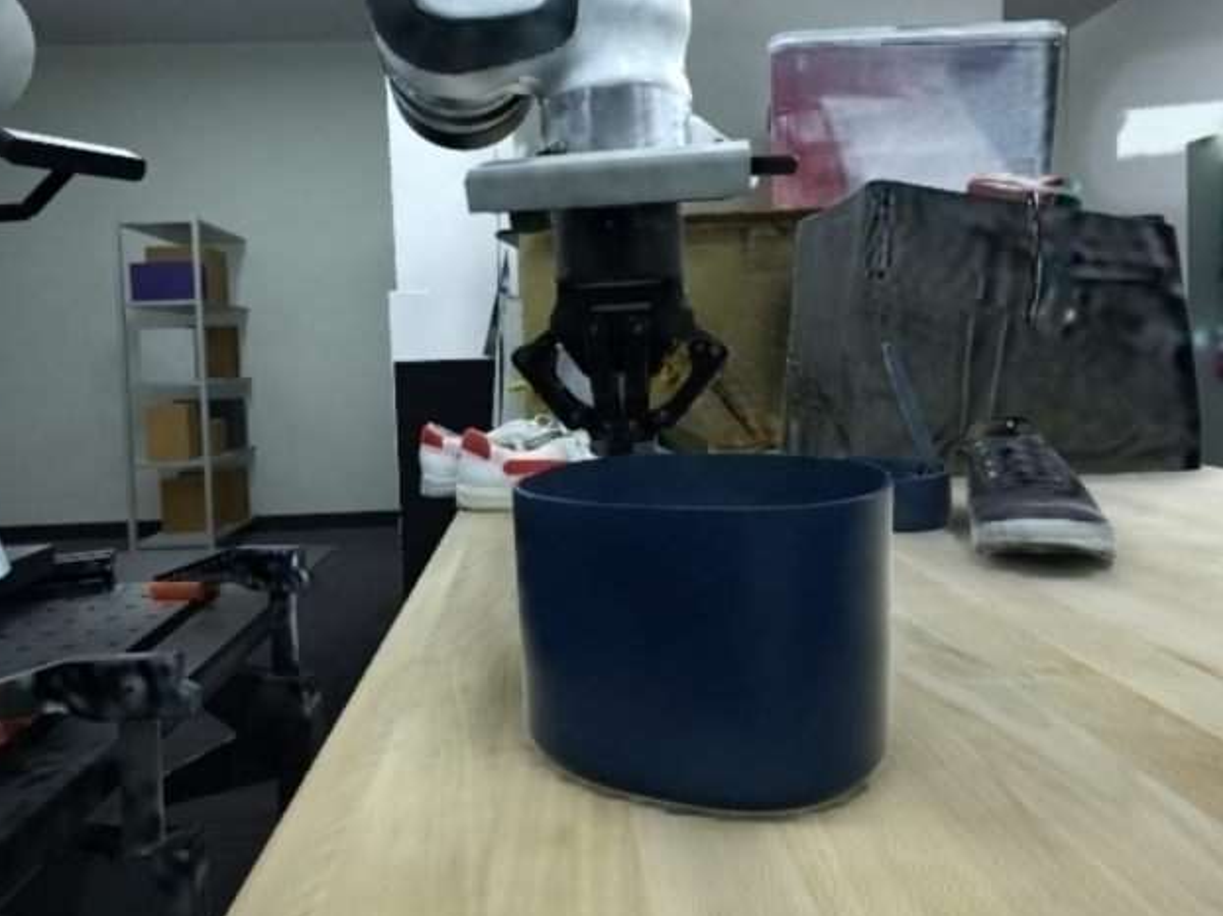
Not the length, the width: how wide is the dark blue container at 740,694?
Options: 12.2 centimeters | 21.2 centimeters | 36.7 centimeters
12.2 centimeters

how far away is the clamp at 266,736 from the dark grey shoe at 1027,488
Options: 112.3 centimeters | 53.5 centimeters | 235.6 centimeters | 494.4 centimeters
53.5 centimeters

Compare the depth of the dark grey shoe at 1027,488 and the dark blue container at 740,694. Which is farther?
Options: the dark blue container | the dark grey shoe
the dark grey shoe

